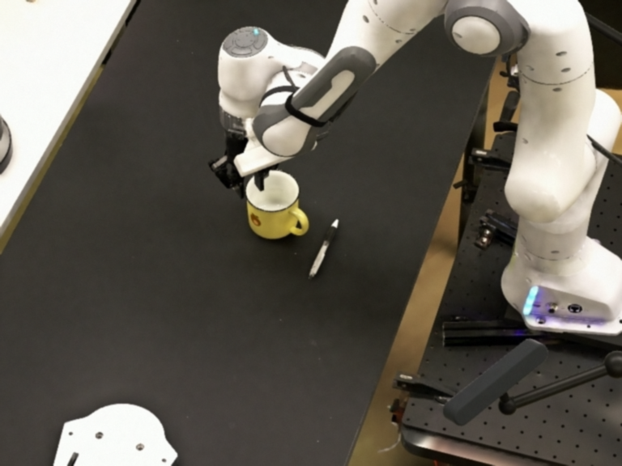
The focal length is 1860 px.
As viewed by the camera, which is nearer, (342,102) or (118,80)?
(342,102)

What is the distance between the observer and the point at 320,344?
121.83 inches

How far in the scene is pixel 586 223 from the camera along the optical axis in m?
2.936

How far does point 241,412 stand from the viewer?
3010mm

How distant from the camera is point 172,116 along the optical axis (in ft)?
11.226

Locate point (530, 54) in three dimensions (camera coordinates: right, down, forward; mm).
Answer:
(312, -255, 2656)

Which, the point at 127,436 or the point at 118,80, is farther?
the point at 118,80

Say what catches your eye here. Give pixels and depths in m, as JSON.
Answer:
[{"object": "yellow mug", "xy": [266, 221], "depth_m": 3.191}]

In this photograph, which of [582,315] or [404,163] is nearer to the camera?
[582,315]

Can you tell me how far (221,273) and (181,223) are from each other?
134 millimetres

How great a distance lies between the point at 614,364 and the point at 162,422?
0.766 meters

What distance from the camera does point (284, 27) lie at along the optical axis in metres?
3.566

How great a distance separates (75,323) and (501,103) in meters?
1.636

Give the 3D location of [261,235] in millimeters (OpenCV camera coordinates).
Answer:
(-86, 5, 3230)

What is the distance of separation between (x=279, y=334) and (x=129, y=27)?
78.7 centimetres

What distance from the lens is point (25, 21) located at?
3.615 metres

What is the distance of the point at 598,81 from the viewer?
4449 millimetres

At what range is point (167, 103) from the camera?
3.441 m
